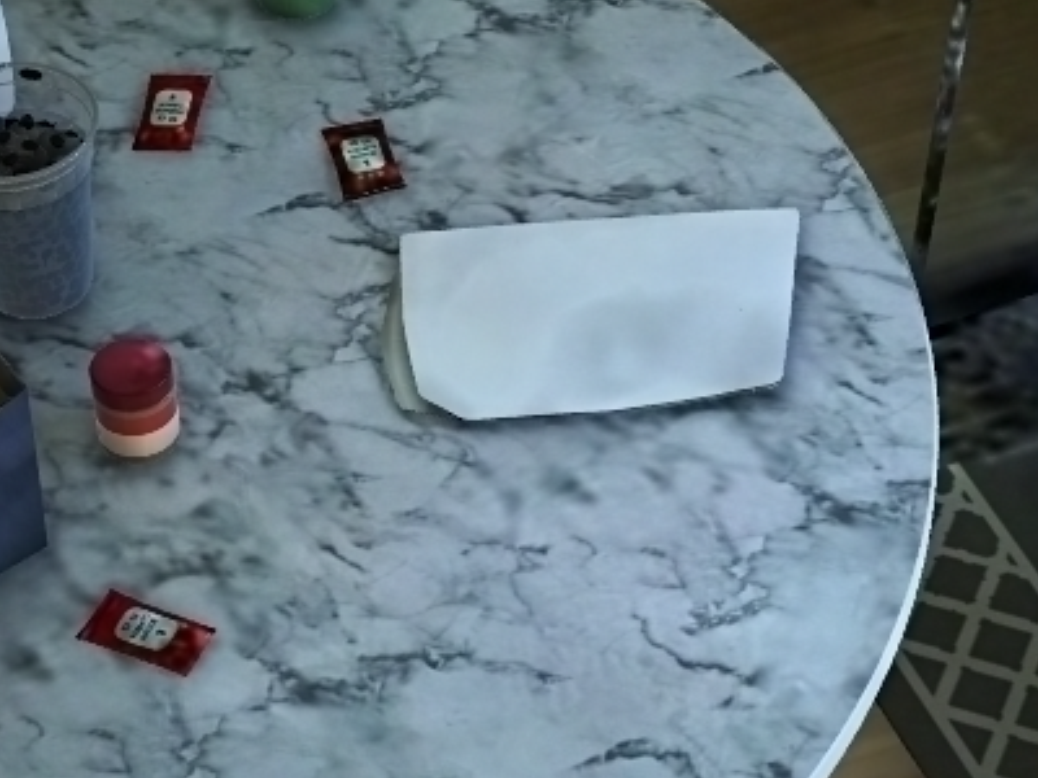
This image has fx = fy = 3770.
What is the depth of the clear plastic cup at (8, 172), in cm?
208.3
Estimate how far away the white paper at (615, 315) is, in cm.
208.2
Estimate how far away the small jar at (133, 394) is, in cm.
202.1
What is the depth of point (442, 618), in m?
1.942
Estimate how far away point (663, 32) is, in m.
2.265
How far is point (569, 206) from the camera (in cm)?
215.9
